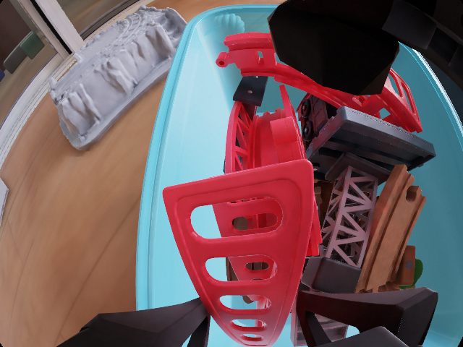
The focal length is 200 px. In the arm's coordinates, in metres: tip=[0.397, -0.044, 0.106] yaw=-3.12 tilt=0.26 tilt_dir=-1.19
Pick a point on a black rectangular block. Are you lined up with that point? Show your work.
Black rectangular block: at (252, 92)
Going straight down, the gripper lands at: (253, 291)
Offset right in the image ≈ 0.003 m
Offset up in the image ≈ 0.160 m
Image right, in the arm's axes = (cos(yaw), sin(yaw)) = (cos(-3.12), sin(-3.12)) = (-1.000, -0.022)
Image up, in the arm's axes = (-sin(yaw), cos(yaw)) = (0.022, -1.000)
Move = offset right × image right + offset up × image up = 0.003 × (-1.000, -0.022) + 0.160 × (0.022, -1.000) = (0.001, -0.160) m
Target = tip + move = (0.397, -0.044) + (0.001, -0.160) = (0.398, -0.204) m
Length of the move = √(0.001² + (-0.160)²) = 0.160 m
Lined up (within 0.02 m)? 0.160 ≥ 0.02, so no
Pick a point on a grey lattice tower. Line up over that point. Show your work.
Grey lattice tower: at (362, 178)
Going straight down, the gripper lands at: (253, 291)
Offset right in the image ≈ 0.082 m
Offset up in the image ≈ 0.077 m
Image right, in the arm's axes = (cos(yaw), sin(yaw)) = (cos(-3.12), sin(-3.12)) = (-1.000, -0.022)
Image up, in the arm's axes = (-sin(yaw), cos(yaw)) = (0.022, -1.000)
Move = offset right × image right + offset up × image up = 0.082 × (-1.000, -0.022) + 0.077 × (0.022, -1.000) = (-0.080, -0.079) m
Target = tip + move = (0.397, -0.044) + (-0.080, -0.079) = (0.317, -0.123) m
Length of the move = √((-0.080)² + (-0.079)²) = 0.112 m
Lined up before moving (within 0.02 m)? 0.112 ≥ 0.02, so no
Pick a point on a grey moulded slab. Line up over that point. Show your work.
Grey moulded slab: at (153, 46)
Going straight down, the gripper lands at: (253, 291)
Offset right in the image ≈ -0.149 m
Offset up in the image ≈ 0.325 m
Image right, in the arm's axes = (cos(yaw), sin(yaw)) = (cos(-3.12), sin(-3.12)) = (-1.000, -0.022)
Image up, in the arm's axes = (-sin(yaw), cos(yaw)) = (0.022, -1.000)
Move = offset right × image right + offset up × image up = -0.149 × (-1.000, -0.022) + 0.325 × (0.022, -1.000) = (0.156, -0.322) m
Target = tip + move = (0.397, -0.044) + (0.156, -0.322) = (0.553, -0.366) m
Length of the move = √(0.156² + (-0.322)²) = 0.358 m
Lined up before moving (within 0.02 m)? 0.358 ≥ 0.02, so no
